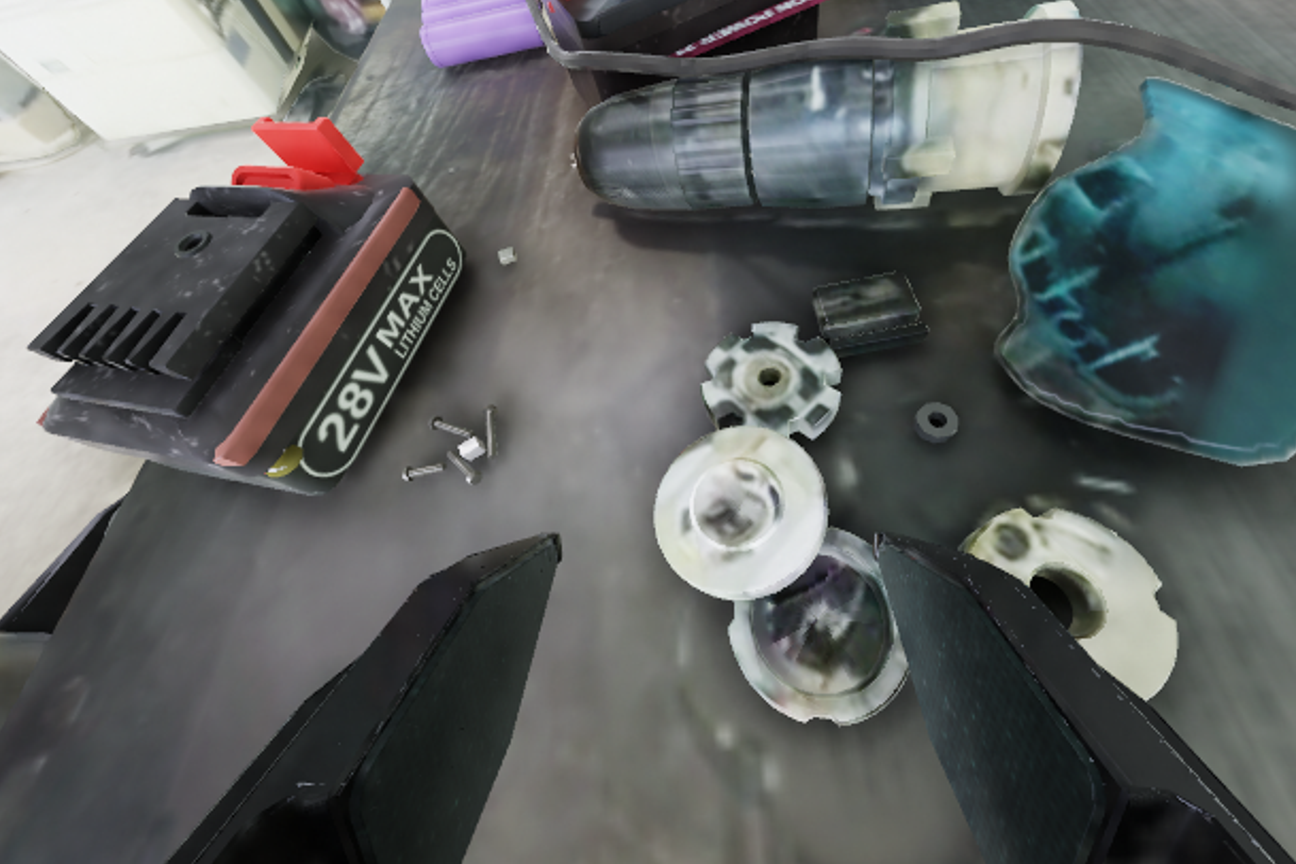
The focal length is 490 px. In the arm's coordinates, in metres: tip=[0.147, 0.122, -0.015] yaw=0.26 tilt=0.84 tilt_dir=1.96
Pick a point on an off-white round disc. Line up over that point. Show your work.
Off-white round disc: at (733, 499)
Going straight down, the gripper lands at: (730, 565)
Gap right in the picture ≈ 0.001 m
Gap up in the picture ≈ 0.017 m
Picture right, in the arm's axes = (cos(yaw), sin(yaw)) = (cos(0.26), sin(0.26)) = (0.966, 0.257)
Picture up, in the arm's axes = (-sin(yaw), cos(yaw)) = (-0.257, 0.966)
Move = gap right * picture right + gap up * picture up = 0.001 * (0.966, 0.257) + 0.017 * (-0.257, 0.966) = (-0.003, 0.017) m
Goal = tip + move = (0.147, 0.122) + (-0.003, 0.017) = (0.144, 0.139) m
Length of the move = sqrt((-0.003)^2 + 0.017^2) = 0.017 m
Lined up to begin with (within 0.02 m)? 0.017 < 0.02, so yes
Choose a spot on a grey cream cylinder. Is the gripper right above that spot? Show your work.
Grey cream cylinder: at (988, 135)
Going straight down, the gripper lands at: (730, 565)
Gap right in the picture ≈ 0.079 m
Gap up in the picture ≈ 0.113 m
Picture right, in the arm's axes = (cos(yaw), sin(yaw)) = (cos(0.26), sin(0.26)) = (0.966, 0.257)
Picture up, in the arm's axes = (-sin(yaw), cos(yaw)) = (-0.257, 0.966)
Move = gap right * picture right + gap up * picture up = 0.079 * (0.966, 0.257) + 0.113 * (-0.257, 0.966) = (0.047, 0.129) m
Goal = tip + move = (0.147, 0.122) + (0.047, 0.129) = (0.194, 0.251) m
Length of the move = sqrt(0.047^2 + 0.129^2) = 0.137 m
Lined up (within 0.02 m)? 0.137 >= 0.02, so no
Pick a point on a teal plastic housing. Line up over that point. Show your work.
Teal plastic housing: at (1122, 313)
Going straight down, the gripper lands at: (730, 565)
Gap right in the picture ≈ 0.103 m
Gap up in the picture ≈ 0.058 m
Picture right, in the arm's axes = (cos(yaw), sin(yaw)) = (cos(0.26), sin(0.26)) = (0.966, 0.257)
Picture up, in the arm's axes = (-sin(yaw), cos(yaw)) = (-0.257, 0.966)
Move = gap right * picture right + gap up * picture up = 0.103 * (0.966, 0.257) + 0.058 * (-0.257, 0.966) = (0.085, 0.082) m
Goal = tip + move = (0.147, 0.122) + (0.085, 0.082) = (0.232, 0.204) m
Length of the move = sqrt(0.085^2 + 0.082^2) = 0.118 m
Lined up to begin with (within 0.02 m)? 0.118 >= 0.02, so no
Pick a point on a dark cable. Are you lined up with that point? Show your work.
Dark cable: at (1158, 45)
Going straight down, the gripper lands at: (730, 565)
Gap right in the picture ≈ 0.115 m
Gap up in the picture ≈ 0.116 m
Picture right, in the arm's axes = (cos(yaw), sin(yaw)) = (cos(0.26), sin(0.26)) = (0.966, 0.257)
Picture up, in the arm's axes = (-sin(yaw), cos(yaw)) = (-0.257, 0.966)
Move = gap right * picture right + gap up * picture up = 0.115 * (0.966, 0.257) + 0.116 * (-0.257, 0.966) = (0.081, 0.142) m
Goal = tip + move = (0.147, 0.122) + (0.081, 0.142) = (0.228, 0.264) m
Length of the move = sqrt(0.081^2 + 0.142^2) = 0.163 m
Lined up (within 0.02 m)? 0.163 >= 0.02, so no
